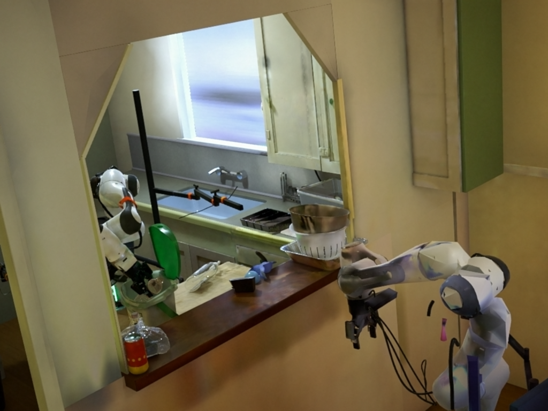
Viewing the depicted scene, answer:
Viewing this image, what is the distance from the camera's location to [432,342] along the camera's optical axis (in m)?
3.991

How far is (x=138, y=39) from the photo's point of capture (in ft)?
8.056

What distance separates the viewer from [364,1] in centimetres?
322.8

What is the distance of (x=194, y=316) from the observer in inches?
116.82

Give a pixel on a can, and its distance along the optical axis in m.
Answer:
[135, 349], 2.558 m

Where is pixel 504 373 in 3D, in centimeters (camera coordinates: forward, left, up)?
(225.3, -66.8, -48.7)

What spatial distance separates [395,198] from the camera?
3583 millimetres

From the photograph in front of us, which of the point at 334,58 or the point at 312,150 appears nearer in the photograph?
the point at 334,58

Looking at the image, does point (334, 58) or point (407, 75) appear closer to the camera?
point (334, 58)

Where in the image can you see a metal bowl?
(314, 223)

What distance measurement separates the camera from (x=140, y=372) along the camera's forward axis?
2584 mm

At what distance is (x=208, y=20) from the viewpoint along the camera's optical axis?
8.688ft

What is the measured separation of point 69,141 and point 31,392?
2770mm

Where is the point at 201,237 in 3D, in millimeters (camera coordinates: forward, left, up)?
(4686, 436, -192)

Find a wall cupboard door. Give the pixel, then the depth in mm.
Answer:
[429, 18], 3351 mm

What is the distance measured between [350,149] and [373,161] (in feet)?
0.579

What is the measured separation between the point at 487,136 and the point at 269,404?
5.075 ft

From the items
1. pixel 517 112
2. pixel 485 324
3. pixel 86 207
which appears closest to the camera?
pixel 485 324

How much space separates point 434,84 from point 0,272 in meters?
2.044

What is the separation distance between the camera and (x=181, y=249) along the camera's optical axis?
4.869m
